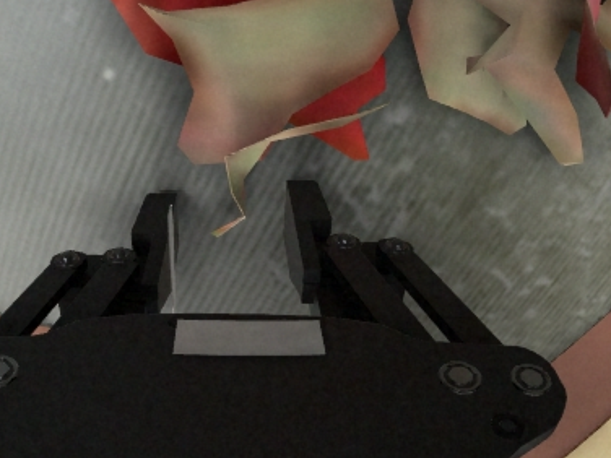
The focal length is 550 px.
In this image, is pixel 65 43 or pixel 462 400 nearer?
pixel 462 400

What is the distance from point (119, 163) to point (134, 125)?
0.42 inches

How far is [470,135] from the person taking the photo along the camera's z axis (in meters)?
0.134

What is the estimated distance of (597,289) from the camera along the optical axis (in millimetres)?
168

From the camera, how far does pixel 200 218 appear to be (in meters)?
0.137

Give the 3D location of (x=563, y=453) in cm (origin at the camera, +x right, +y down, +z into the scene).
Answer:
(11.7, 10.2, 21.5)

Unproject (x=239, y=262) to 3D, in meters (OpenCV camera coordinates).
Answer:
(-0.017, 0.009, 0.145)

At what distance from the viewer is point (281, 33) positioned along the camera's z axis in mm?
103

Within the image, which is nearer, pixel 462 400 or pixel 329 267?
pixel 462 400

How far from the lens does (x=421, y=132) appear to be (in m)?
0.132

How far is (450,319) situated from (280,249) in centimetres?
6.6

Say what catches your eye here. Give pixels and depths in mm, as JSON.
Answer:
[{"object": "thin curled scrap", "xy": [242, 168], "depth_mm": 122}]

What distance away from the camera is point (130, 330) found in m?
0.072

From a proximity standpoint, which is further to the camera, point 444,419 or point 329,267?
point 329,267

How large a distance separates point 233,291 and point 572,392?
14.0cm

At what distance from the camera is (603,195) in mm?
149

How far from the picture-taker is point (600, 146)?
141 millimetres

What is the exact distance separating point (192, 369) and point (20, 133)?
0.283ft
